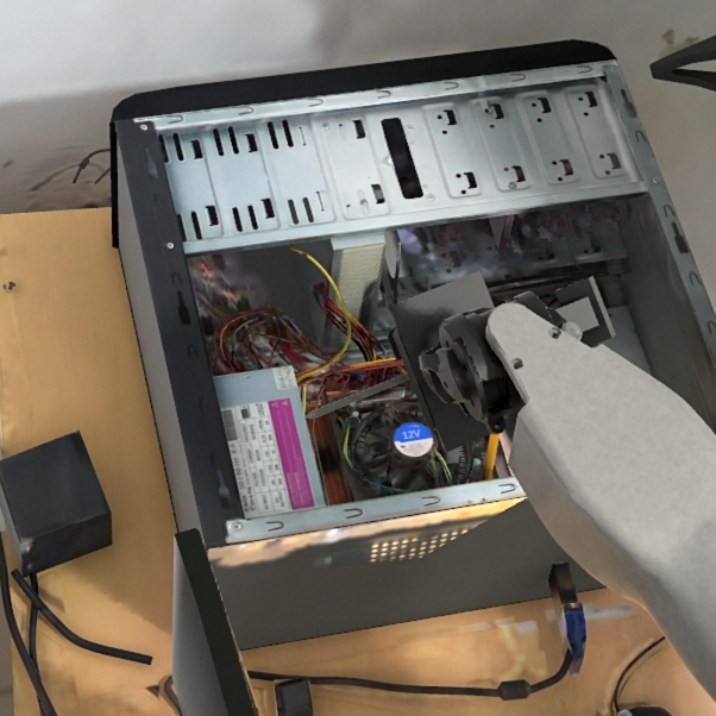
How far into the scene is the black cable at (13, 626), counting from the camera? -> approximately 1.66 metres
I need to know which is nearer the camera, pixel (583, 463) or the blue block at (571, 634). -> pixel (583, 463)
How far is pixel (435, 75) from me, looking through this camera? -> approximately 1.78 metres
